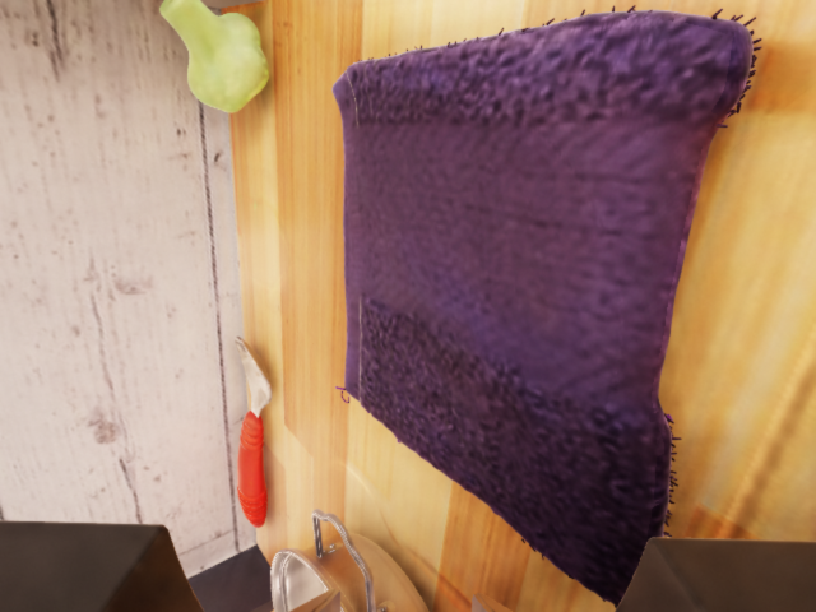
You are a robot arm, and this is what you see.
Q: Where's the green toy vegetable at [227, 55] relative to the claw, left or right?
A: left
Q: Relative distance to fingertips: is the surface at [375, 343] or the utensil at [249, 443] closer?
A: the surface at [375, 343]
Q: relative position of the surface at [383, 200] wrt fingertips in gripper coords
In inches, please.
A: left by 0.3 inches; up by 4.4 inches; forward by 1.0 inches
